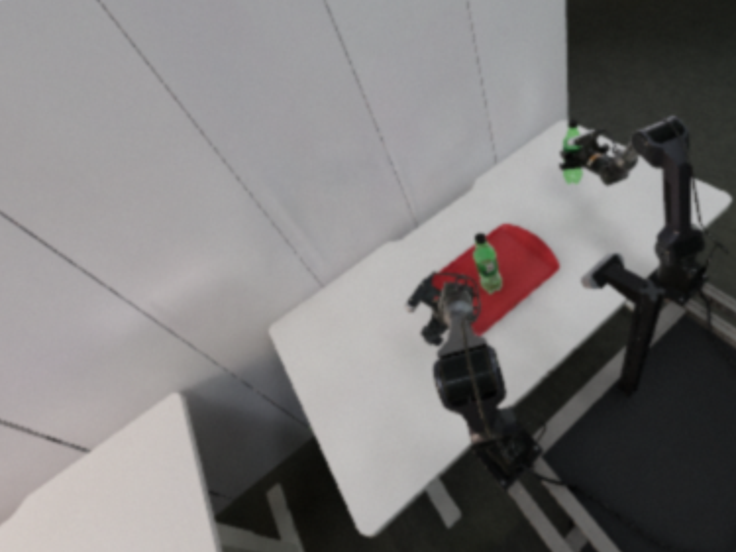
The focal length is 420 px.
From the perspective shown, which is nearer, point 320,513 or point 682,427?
point 682,427

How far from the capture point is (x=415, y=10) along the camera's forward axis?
1.023m

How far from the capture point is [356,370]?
4.239 ft

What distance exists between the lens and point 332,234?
54.45 inches

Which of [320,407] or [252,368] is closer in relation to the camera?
[320,407]

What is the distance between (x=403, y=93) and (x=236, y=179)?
52.5 centimetres

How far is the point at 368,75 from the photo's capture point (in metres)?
1.088

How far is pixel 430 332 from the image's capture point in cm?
100.6

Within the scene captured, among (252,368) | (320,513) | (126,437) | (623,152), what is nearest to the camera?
(623,152)

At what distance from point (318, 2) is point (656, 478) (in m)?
1.271

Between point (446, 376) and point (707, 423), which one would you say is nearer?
point (446, 376)

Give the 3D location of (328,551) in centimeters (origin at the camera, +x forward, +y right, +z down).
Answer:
(179.8, -10.4, 97.9)

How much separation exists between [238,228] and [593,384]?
0.990m

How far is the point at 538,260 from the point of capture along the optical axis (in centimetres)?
124.9

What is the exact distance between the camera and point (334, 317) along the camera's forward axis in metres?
1.426

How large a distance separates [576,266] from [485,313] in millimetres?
312

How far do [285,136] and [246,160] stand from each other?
4.52 inches

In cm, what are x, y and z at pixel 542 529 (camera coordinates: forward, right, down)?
(87.4, 35.8, 48.3)

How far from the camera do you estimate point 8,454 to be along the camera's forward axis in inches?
53.18

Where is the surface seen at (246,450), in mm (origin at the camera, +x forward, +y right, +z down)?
(1871, -431, 640)

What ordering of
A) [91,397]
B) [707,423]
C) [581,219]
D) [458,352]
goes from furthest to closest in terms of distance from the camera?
1. [91,397]
2. [581,219]
3. [707,423]
4. [458,352]

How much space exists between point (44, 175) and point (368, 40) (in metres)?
0.764

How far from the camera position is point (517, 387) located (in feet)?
3.561
